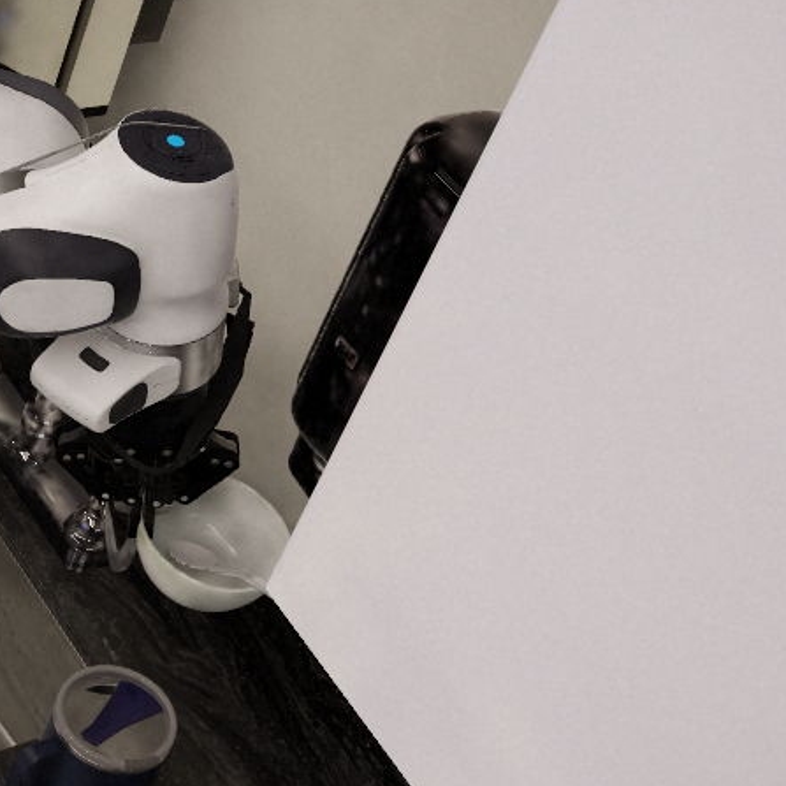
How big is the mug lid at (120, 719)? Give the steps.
True span ≈ 8.8 cm
Endpoints: (61, 689), (172, 745)
Apparent span = √((172 − 61)² + (745 − 689)²) = 124 px
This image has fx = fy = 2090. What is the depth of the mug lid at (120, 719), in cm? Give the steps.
Distance = focal length × true span ÷ apparent span = 2090 × 8.8 ÷ 124 = 148.3 cm
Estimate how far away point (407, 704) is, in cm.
101.8
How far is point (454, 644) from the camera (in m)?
0.980
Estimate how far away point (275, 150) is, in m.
1.535
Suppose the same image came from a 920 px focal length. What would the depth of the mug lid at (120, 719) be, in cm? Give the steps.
Distance = focal length × true span ÷ apparent span = 920 × 8.8 ÷ 124 = 65.3 cm
